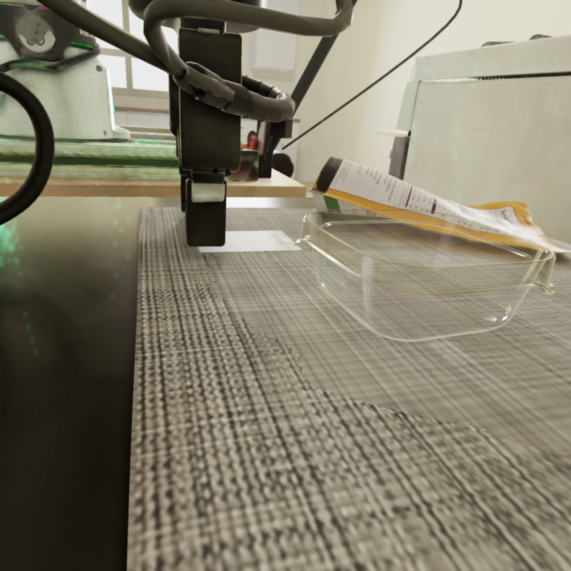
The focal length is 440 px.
Query: Work out which of the black mug located at (39, 119) and the clear container located at (406, 283) is closer to the camera. Format: JSON
Result: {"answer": "clear container"}
Query: Based on this photo, what's the distance between the black mug located at (39, 119) and the spot at pixel (513, 232)? I need it in centimeters. Format: JSON
Result: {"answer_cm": 30.7}
Query: Can you tell how far the spot at pixel (64, 109) is from the camera? I need it in centimeters. Format: JSON
Result: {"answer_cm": 52.4}
Query: distance from the clear container located at (406, 283) to the spot at pixel (312, 341)? I need it in centimeters. Format: JSON
Result: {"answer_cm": 4.3}
Query: From where the camera is, is the spot at pixel (162, 315) the more distant one compared to the spot at pixel (374, 387)? Format: JSON
Result: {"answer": true}
Query: Please tell me the depth of the spot at pixel (265, 163) as seen from the camera. I need it in centimeters. Format: JSON
Result: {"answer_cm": 23.9}
